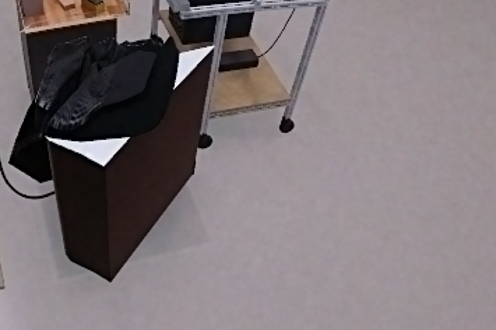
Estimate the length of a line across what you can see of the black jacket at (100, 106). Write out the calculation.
Actual span: about 25.5 cm
Edges: (40, 83), (153, 128)
Apparent span = sqrt((153 - 40)^2 + (128 - 83)^2) = 122 px
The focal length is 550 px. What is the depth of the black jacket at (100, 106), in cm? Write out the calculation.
Depth = focal length * actual span / apparent span = 550 * 25.5 / 122 = 115.0 cm
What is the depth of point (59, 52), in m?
1.14
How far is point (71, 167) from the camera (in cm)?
113.4
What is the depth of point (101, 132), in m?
1.09
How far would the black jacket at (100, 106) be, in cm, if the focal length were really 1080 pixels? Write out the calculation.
Depth = focal length * actual span / apparent span = 1080 * 25.5 / 122 = 225.7 cm
